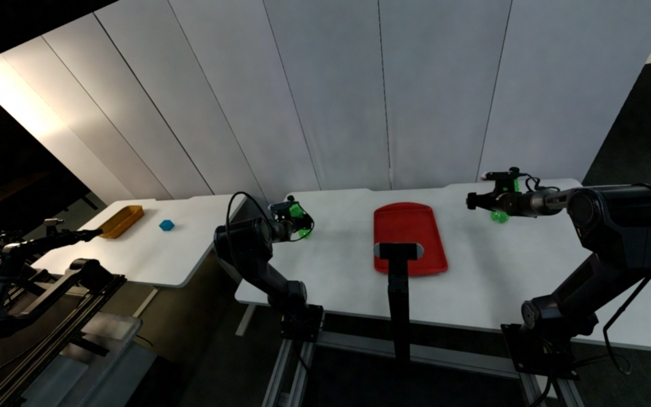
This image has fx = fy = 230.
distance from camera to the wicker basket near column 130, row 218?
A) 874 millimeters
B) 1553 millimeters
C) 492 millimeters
B
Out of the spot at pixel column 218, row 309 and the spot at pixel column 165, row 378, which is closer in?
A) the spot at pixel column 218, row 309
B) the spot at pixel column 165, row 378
B
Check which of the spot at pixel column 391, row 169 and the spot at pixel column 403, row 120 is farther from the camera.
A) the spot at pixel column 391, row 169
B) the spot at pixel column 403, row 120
A
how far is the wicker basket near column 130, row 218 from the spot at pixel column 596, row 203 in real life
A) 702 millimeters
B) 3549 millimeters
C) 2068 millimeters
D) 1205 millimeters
C
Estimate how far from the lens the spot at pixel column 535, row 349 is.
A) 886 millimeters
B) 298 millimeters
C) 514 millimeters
C
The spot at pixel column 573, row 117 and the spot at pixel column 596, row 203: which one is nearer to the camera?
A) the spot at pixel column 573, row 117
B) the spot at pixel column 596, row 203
B
